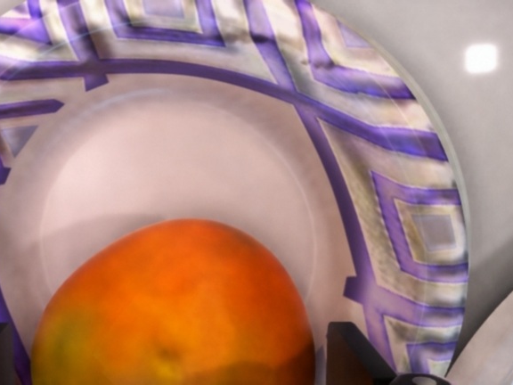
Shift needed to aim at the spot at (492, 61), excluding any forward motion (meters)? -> 0.096m to the right, 0.080m up.
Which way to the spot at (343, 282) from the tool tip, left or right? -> Right.
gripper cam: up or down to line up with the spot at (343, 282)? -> Up.
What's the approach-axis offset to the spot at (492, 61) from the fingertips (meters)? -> 0.021m.
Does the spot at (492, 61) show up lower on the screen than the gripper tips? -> No.
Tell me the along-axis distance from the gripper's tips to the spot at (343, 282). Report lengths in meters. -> 0.011m.
